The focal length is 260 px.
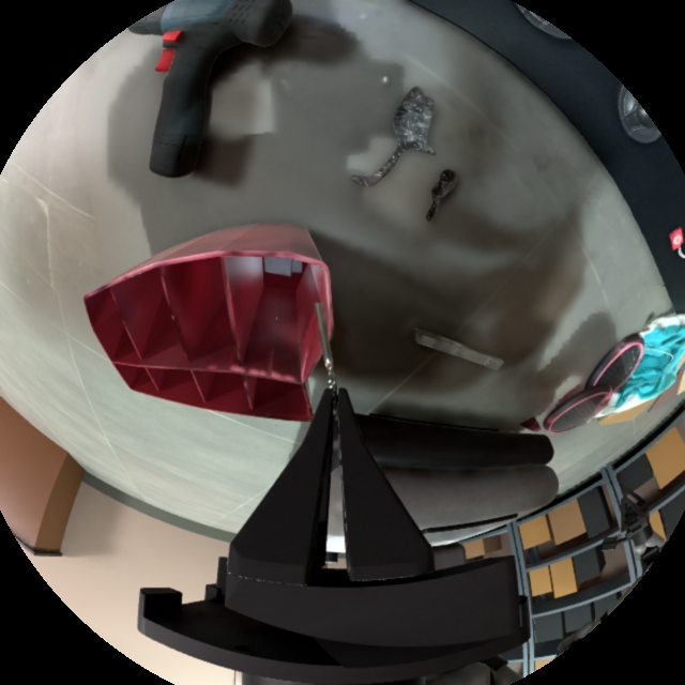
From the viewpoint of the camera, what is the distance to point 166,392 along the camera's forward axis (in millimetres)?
214

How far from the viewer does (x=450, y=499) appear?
0.903ft

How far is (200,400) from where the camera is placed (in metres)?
0.218

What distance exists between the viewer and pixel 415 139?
0.174 meters

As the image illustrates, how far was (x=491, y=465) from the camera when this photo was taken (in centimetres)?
34.5

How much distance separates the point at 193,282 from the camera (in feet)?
0.588

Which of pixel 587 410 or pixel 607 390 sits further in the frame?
pixel 587 410

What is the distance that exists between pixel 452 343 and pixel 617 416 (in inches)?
35.79

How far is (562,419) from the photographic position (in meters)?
0.445

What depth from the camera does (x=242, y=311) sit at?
18.4 centimetres

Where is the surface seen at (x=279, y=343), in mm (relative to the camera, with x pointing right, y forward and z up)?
(-52, 213, 0)

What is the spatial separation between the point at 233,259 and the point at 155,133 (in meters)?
0.154

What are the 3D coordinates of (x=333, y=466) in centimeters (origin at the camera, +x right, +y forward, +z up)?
(-1.2, 31.6, -16.1)

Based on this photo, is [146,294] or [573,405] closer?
[146,294]

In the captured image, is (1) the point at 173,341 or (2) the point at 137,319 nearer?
(2) the point at 137,319

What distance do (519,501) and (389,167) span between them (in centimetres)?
48.6

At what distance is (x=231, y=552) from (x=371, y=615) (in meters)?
0.035

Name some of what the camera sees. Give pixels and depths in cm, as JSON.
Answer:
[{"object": "silver utility knife", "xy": [451, 345], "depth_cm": 32.5}, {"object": "pink-rimmed grey disc", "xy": [574, 413], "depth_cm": 42.6}, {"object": "red plastic bin", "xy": [241, 346], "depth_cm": 18.3}]
